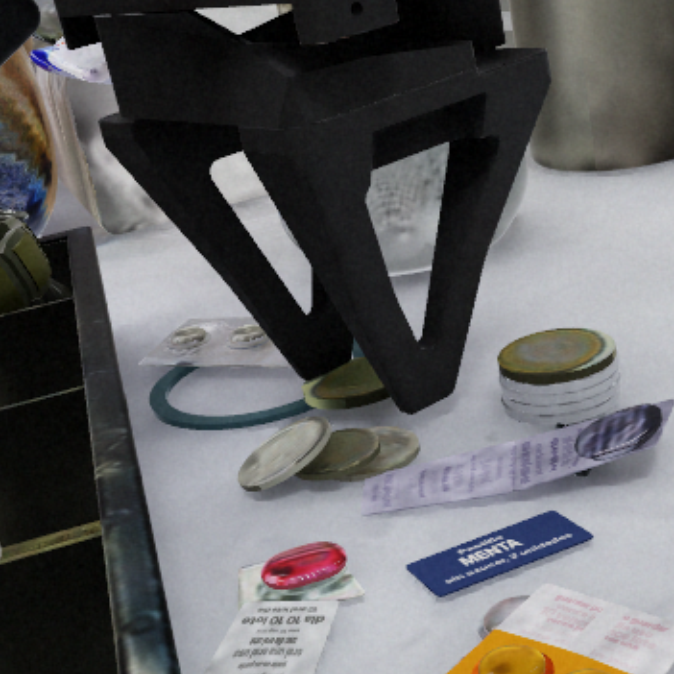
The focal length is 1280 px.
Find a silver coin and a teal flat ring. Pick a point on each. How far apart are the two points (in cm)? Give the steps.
Silver coin: at (277, 448), depth: about 28.4 cm
Teal flat ring: at (169, 411), depth: about 32.4 cm
Offset across the image: about 3.2 cm
Depth offset = 32.4 - 28.4 = 4.0 cm
Distance = sqrt(offset across the image^2 + depth offset^2) = sqrt(3.2^2 + 4.0^2) = 5.1 cm
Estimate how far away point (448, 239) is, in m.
0.280
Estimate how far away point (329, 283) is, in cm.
26.3
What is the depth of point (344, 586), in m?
0.234
